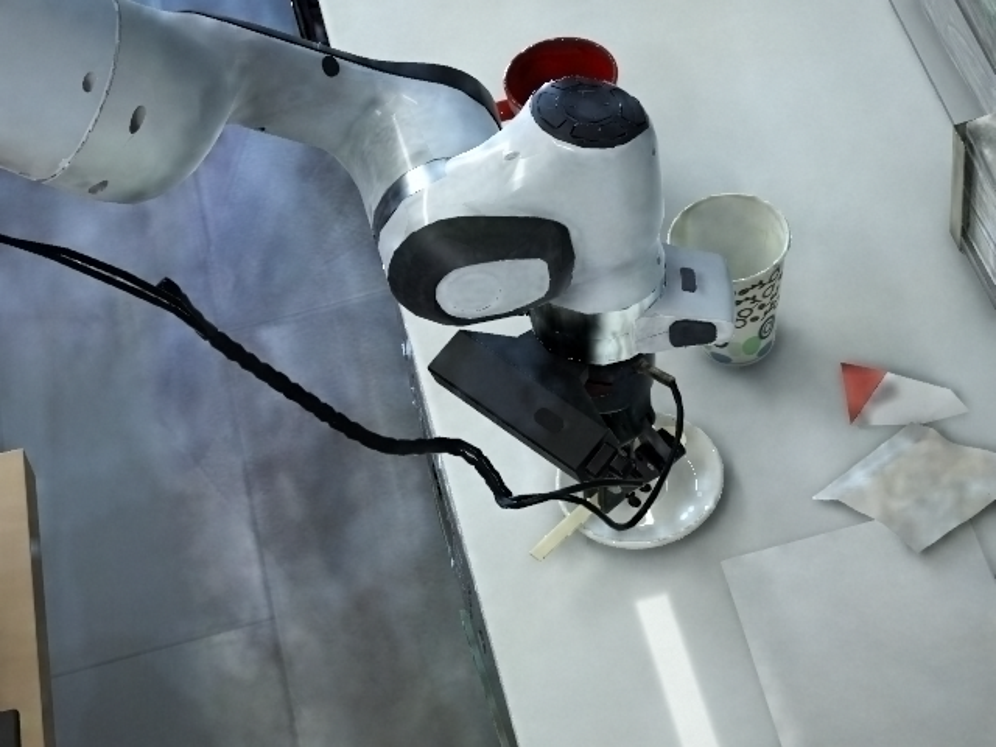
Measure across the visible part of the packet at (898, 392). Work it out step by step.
Physical span ≈ 7.6 cm
Endpoints: (846, 394), (952, 391)
Apparent span = √((952 - 846)² + (394 - 391)²) = 106 px
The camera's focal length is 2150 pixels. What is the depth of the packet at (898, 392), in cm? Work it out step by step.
Distance from the camera = focal length · physical span / apparent span = 2150 · 7.6 / 106 = 154.2 cm
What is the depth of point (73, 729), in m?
2.518
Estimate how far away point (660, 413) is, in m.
1.578
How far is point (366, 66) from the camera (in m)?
1.329
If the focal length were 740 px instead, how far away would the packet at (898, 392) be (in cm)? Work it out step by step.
Distance from the camera = focal length · physical span / apparent span = 740 · 7.6 / 106 = 53.1 cm
